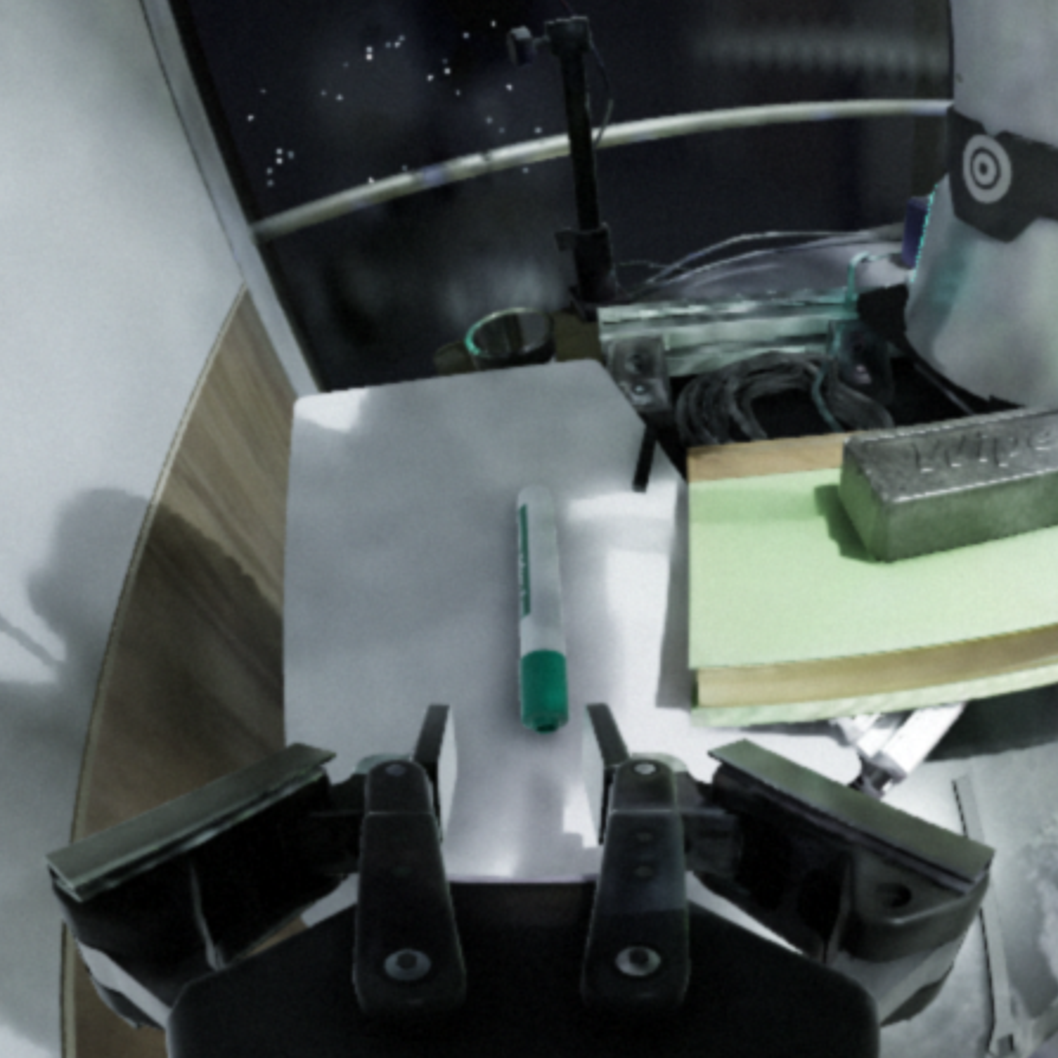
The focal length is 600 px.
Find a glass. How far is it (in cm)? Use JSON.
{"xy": [531, 325], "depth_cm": 44.0}
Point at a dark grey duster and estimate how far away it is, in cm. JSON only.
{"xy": [947, 481], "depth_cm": 17.6}
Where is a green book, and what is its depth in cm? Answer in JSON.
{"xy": [758, 559], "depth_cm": 21.3}
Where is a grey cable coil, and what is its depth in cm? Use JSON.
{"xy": [848, 398], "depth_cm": 34.1}
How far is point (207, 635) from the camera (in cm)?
44.4
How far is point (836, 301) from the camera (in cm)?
38.1
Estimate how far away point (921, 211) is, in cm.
43.9
